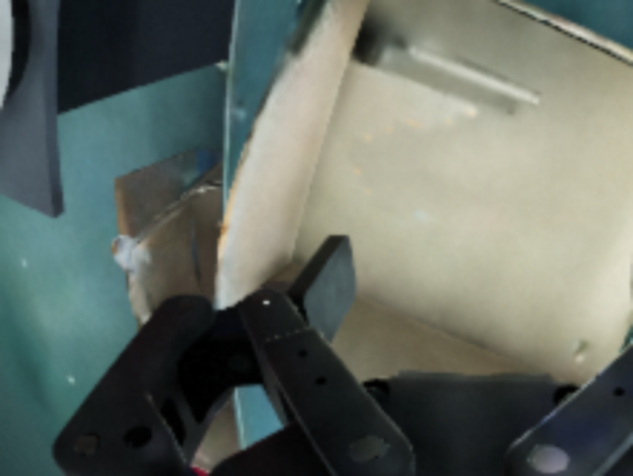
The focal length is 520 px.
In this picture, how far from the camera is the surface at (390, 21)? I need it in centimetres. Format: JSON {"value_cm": 23.0}
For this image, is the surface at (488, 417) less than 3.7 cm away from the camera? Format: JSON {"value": false}
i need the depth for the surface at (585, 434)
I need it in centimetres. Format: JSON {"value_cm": 6.6}
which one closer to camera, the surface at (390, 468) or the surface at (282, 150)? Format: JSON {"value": "surface at (390, 468)"}
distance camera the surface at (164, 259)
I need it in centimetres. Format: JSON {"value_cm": 80.2}
